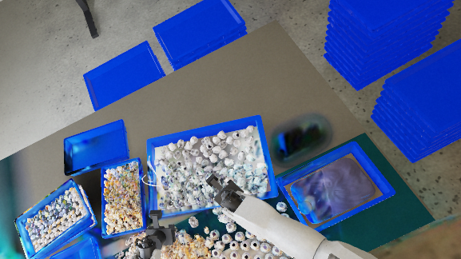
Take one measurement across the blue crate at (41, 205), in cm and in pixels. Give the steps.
Real size ≈ 35.5 cm
Edge pixels: (21, 242), (83, 196)
Size in pixels = √((83 − 21)² + (242 − 196)²) = 77 px
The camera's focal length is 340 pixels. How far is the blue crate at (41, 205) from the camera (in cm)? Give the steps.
Depth = focal length × real size ÷ size in pixels = 340 × 35.5 ÷ 77 = 156.8 cm
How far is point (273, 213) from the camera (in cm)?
107.8
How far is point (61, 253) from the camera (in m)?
1.568
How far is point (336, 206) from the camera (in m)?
1.372
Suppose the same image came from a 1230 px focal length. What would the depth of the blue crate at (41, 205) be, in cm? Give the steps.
Depth = focal length × real size ÷ size in pixels = 1230 × 35.5 ÷ 77 = 567.1 cm
